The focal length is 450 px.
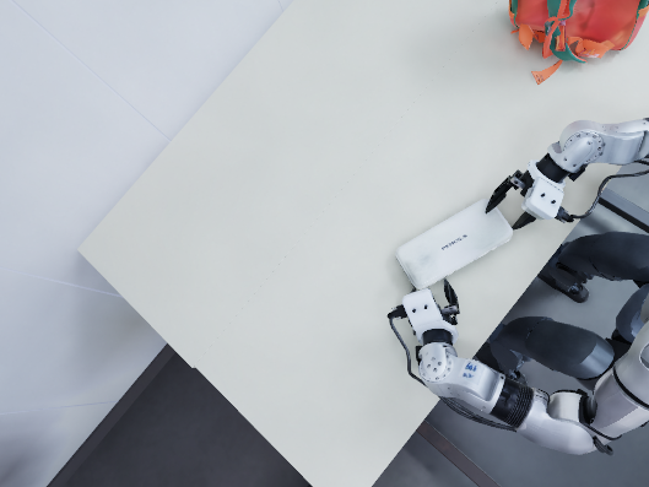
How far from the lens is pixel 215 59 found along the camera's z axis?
3.359 ft

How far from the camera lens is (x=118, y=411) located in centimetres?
164.6

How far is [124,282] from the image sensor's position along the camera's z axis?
0.984 metres

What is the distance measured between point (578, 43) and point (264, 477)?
151.3 cm

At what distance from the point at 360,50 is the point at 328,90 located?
114 mm

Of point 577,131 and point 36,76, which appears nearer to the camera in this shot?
point 577,131

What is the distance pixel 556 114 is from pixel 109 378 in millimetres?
1473

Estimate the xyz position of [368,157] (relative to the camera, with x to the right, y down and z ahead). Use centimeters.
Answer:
(9.2, -17.6, 93.6)

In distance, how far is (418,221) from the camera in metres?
0.877

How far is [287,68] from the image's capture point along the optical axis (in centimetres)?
103.8

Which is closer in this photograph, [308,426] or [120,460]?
[308,426]

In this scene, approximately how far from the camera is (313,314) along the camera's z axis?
0.874m

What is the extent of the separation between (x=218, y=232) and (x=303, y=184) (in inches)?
8.08

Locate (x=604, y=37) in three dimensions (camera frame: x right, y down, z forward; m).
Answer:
(0.523, -0.385, 0.842)

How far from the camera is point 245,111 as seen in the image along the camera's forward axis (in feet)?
3.386

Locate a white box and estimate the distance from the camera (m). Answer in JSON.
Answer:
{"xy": [421, 265], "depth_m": 0.820}

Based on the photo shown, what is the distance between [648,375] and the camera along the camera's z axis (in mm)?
491

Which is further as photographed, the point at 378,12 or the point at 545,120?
the point at 378,12
